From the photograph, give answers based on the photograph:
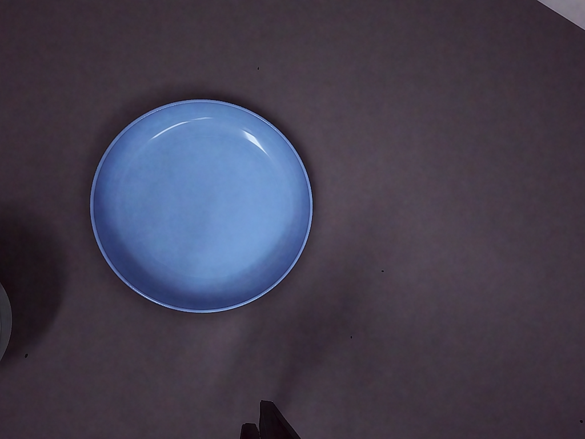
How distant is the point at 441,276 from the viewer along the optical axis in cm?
39.3

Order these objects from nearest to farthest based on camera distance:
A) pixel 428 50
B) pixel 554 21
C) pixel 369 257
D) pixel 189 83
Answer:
pixel 189 83, pixel 369 257, pixel 428 50, pixel 554 21

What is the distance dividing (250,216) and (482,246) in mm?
287

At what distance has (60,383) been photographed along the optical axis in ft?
0.961

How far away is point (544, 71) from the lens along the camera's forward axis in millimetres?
456

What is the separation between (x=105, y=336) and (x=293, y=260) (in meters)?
0.185

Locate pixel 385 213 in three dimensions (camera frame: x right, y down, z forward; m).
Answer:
(0.106, -0.007, 0.382)

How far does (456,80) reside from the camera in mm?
420

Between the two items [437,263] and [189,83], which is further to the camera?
[437,263]

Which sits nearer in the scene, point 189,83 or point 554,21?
point 189,83

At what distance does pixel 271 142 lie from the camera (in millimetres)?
341

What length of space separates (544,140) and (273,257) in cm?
39.9

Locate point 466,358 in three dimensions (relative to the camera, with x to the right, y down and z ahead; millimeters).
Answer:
(204, 163, 392)

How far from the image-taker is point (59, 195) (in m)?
0.304

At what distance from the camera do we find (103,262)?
12.13 inches

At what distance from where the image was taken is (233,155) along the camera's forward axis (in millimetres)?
340

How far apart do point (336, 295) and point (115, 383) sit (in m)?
0.226
